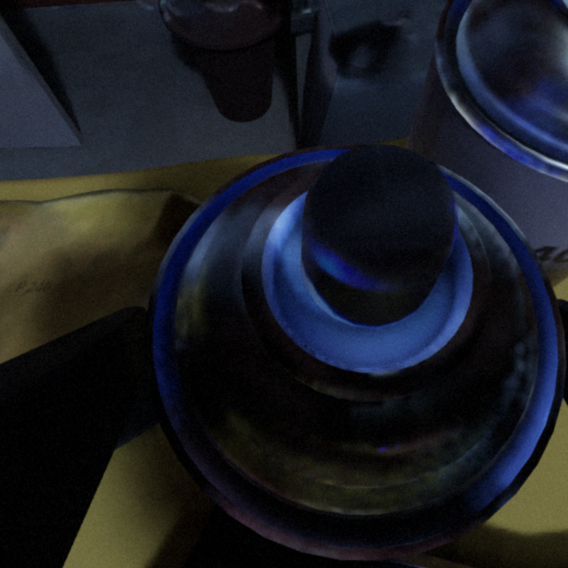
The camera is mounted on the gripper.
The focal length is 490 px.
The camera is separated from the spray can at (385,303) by 5.0 centimetres.
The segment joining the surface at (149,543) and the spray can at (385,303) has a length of 20.5 centimetres.
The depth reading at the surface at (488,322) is 6.5 centimetres.
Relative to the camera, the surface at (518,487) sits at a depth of 7.1 centimetres.
